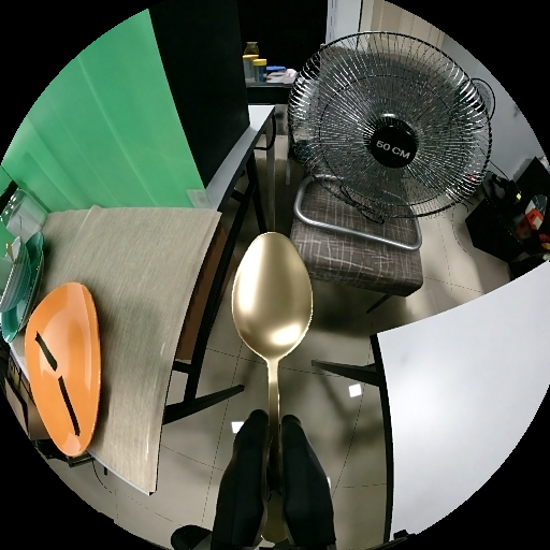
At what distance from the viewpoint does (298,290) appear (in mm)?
115

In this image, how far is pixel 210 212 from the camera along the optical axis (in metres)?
0.232

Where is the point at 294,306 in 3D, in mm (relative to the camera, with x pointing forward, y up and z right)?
(114, -18, 11)

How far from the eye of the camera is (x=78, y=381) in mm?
139

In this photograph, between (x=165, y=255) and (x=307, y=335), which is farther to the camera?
(x=307, y=335)

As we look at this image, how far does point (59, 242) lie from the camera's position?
242 mm

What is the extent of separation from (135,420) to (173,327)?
4.48 inches

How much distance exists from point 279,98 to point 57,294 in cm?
61.3

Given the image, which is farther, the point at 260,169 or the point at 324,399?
the point at 260,169

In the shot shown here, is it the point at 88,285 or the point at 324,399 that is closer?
the point at 88,285

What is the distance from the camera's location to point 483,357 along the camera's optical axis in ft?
0.466

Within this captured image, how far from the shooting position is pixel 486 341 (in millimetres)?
150

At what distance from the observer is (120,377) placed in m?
0.153

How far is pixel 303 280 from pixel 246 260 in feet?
0.112

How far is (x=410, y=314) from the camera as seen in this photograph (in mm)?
903

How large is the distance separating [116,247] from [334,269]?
50.4cm

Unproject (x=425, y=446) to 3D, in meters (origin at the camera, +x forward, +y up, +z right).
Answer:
(0.113, -0.175, 0.154)
